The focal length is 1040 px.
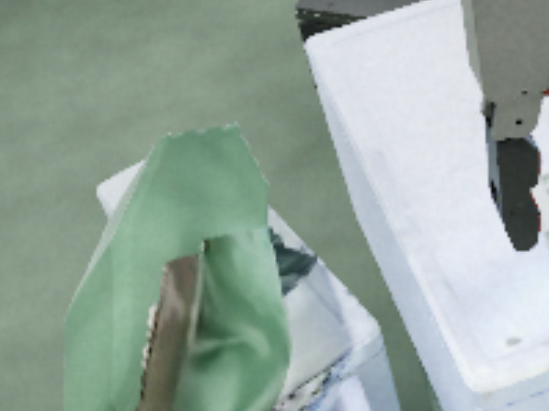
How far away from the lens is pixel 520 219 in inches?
35.95

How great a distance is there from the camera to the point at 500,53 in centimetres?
78.0

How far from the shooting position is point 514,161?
86.2cm

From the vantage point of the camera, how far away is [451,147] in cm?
111.7

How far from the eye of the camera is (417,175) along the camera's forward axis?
109.9cm

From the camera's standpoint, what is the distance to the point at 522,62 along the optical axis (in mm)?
788

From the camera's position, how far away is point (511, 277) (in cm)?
97.4

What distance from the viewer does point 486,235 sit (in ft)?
3.338

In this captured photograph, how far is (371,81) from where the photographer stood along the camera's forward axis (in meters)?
1.228
